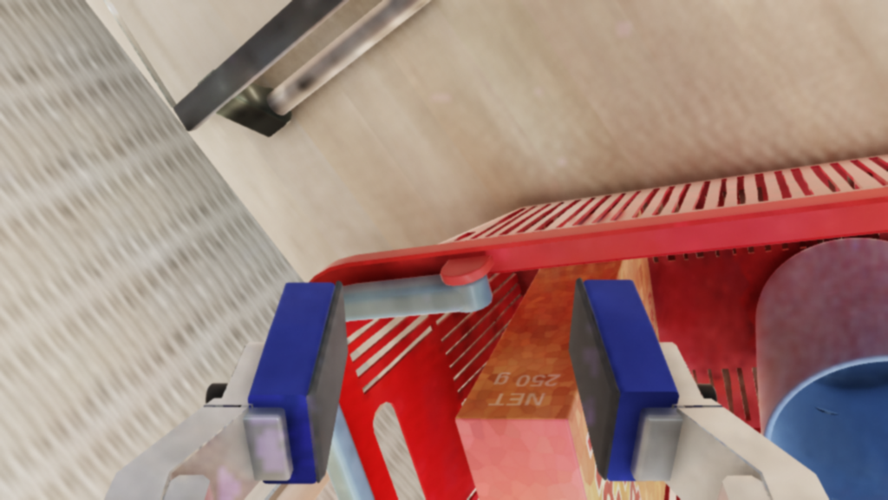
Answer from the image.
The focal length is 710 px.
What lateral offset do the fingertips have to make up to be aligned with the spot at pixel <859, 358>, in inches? right 5.0 inches
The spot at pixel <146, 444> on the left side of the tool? yes
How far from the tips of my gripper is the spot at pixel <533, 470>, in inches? 3.1 inches
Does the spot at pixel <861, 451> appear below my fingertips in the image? yes
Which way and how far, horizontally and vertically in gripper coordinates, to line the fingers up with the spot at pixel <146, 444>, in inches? left 6.9 inches, down 8.4 inches
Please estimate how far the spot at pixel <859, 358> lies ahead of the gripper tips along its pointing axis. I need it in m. 0.053 metres
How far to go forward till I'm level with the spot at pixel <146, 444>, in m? 0.177 metres
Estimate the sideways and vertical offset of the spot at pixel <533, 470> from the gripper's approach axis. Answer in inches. right 0.9 inches, down 2.8 inches
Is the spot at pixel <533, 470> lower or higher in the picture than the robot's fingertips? lower
